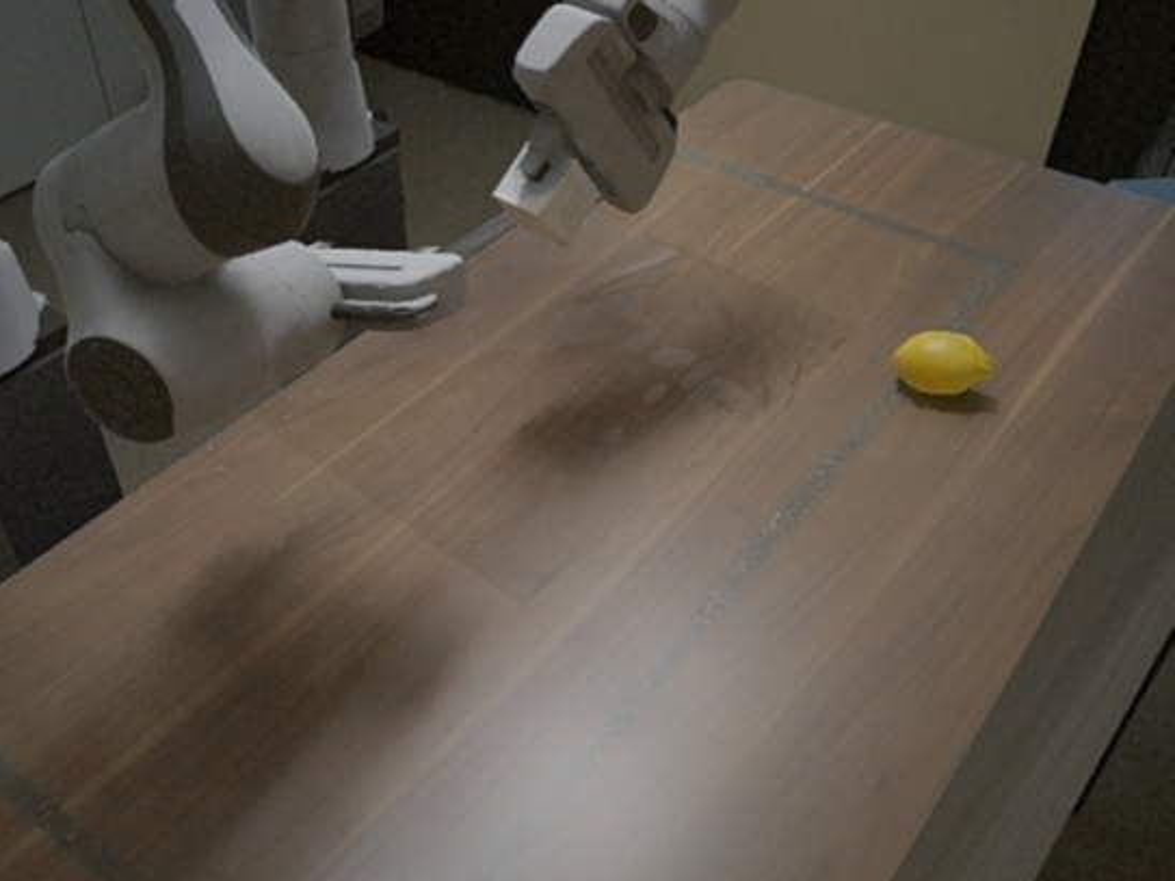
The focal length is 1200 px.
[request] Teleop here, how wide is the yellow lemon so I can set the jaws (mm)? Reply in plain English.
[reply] Around 55 mm, I'd say.
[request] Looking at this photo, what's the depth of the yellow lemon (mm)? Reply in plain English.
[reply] It's 1082 mm away.
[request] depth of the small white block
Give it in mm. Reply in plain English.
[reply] Depth: 953 mm.
